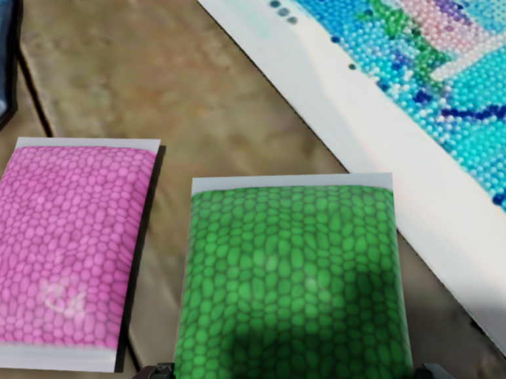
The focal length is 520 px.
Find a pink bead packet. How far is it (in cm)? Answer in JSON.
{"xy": [58, 261], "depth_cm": 13.3}
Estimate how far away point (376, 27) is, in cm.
18.6
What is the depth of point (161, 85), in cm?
18.0
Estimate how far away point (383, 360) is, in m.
0.087
